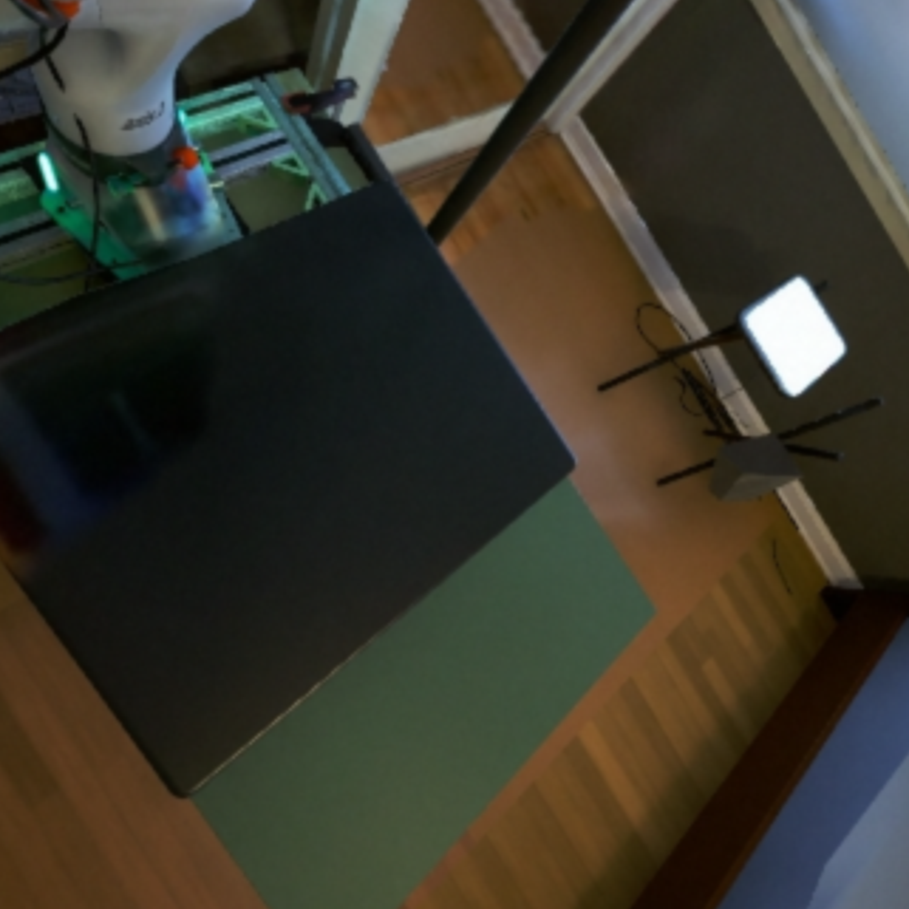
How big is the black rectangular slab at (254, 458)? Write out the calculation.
Physical size ≈ 43.5 cm
Opposite edges: (134, 278), (375, 639)
Size in the image = sqrt((375 - 134)^2 + (639 - 278)^2) = 434 px
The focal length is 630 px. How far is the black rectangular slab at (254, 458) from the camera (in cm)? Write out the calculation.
Distance = focal length * physical size / size in the image = 630 * 43.5 / 434 = 63.1 cm
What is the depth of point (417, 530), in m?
0.682
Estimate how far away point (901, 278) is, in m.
1.635
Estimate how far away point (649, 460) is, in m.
2.087
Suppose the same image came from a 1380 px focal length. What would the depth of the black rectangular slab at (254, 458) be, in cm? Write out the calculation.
Distance = focal length * physical size / size in the image = 1380 * 43.5 / 434 = 138.3 cm
